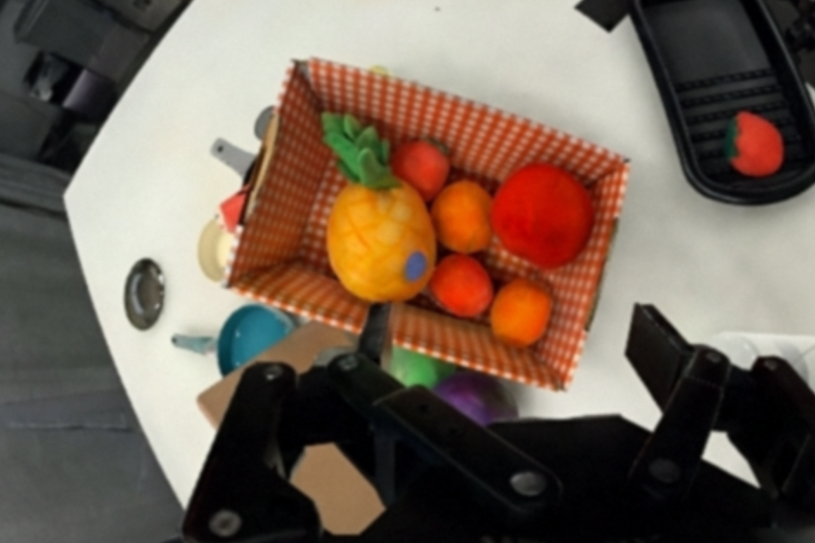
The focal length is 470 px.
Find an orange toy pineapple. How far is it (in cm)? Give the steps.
Pixel: (391, 255)
Edge pixels: (327, 226), (424, 204)
Span in the image = sqrt((424 - 327)^2 + (226 - 204)^2) = 99 px
True span: about 7.4 cm
Distance = focal length * true span / span in the image = 470 * 7.4 / 99 = 35.1 cm
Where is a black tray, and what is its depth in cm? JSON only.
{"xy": [744, 57], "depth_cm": 34.0}
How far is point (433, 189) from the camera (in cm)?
36.3
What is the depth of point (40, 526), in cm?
68.0
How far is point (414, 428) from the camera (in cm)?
8.4
